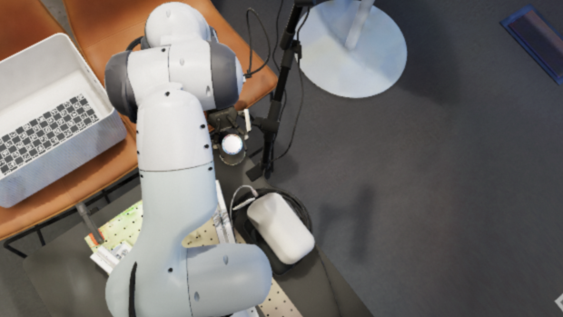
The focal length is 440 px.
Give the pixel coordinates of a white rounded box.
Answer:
(269, 232)

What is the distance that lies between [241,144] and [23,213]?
1.961ft

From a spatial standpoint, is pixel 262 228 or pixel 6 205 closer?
pixel 262 228

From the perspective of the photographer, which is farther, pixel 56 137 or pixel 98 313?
pixel 56 137

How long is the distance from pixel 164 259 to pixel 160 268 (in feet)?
0.049

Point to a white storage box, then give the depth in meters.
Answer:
(18, 91), 1.213 meters

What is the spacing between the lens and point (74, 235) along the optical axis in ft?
3.568

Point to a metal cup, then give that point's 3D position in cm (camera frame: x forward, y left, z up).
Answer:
(229, 143), at (113.4, 13.4, 4.0)

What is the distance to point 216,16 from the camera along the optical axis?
1400mm

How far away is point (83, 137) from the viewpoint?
1.079m

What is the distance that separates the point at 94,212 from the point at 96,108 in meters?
0.299

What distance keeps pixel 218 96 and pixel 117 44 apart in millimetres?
786

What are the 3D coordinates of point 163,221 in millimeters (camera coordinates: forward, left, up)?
(628, 167, -89)

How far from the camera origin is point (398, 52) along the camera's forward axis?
89.53 inches

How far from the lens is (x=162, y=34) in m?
0.725

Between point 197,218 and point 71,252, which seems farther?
point 71,252

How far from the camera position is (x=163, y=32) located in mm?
724

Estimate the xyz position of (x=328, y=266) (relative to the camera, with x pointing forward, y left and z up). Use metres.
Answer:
(1.110, -0.117, -0.271)

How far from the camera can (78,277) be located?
1.055 meters

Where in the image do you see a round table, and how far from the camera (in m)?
(346, 57), 2.236 m

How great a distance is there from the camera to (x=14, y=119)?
1228 millimetres
